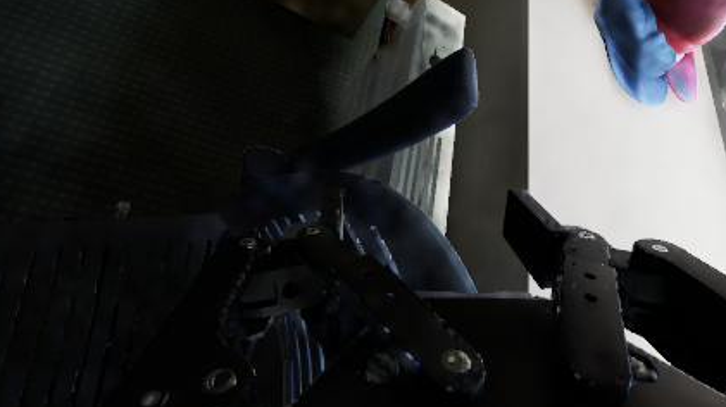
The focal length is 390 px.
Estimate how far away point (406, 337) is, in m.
0.07
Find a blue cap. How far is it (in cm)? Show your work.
Position in the image: (644, 81)
Edge pixels: (608, 59), (658, 31)
Size in the image = √((658 − 608)² + (59 − 31)²) = 57 px
True size ≈ 9.4 cm
Depth = focal length × true size / size in the image = 390 × 9.4 / 57 = 64.3 cm
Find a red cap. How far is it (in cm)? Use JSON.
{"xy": [692, 12], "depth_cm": 63.9}
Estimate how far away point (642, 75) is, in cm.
69.2
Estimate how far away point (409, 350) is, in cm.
7.0
